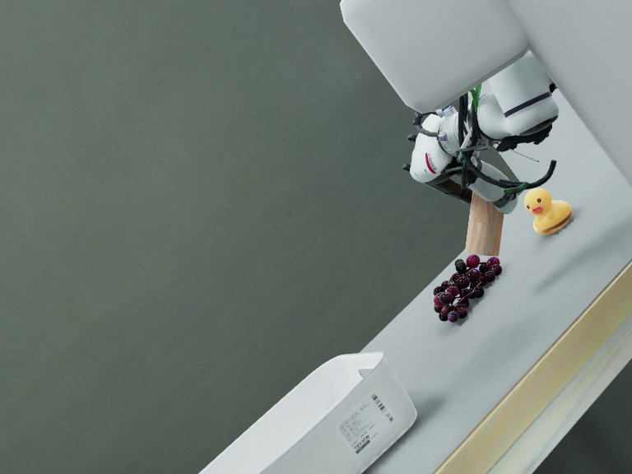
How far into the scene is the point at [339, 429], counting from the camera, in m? 1.76 m
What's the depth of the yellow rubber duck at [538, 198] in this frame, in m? 2.14 m
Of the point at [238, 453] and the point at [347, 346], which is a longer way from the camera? the point at [347, 346]
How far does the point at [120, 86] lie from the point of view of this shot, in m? 2.40 m
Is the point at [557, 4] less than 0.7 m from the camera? no
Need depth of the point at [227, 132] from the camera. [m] 2.49 m
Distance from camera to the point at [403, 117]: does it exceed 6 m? no
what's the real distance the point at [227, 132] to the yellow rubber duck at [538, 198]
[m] 0.60 m
